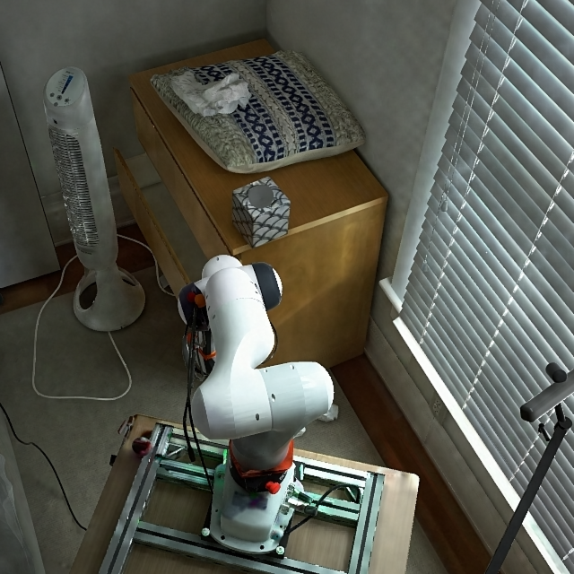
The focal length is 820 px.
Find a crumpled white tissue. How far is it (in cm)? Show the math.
Location: (204, 95)
Opposite edges: (175, 92), (251, 95)
Size in pixels = √((251 − 175)² + (95 − 92)²) = 76 px
Physical size ≈ 21.7 cm
Depth = focal length × physical size ÷ size in pixels = 820 × 21.7 ÷ 76 = 234.1 cm
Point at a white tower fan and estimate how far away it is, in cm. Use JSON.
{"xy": [73, 96], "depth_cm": 220.1}
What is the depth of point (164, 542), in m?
1.641
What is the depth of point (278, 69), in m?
2.432
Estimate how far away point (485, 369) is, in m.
1.993
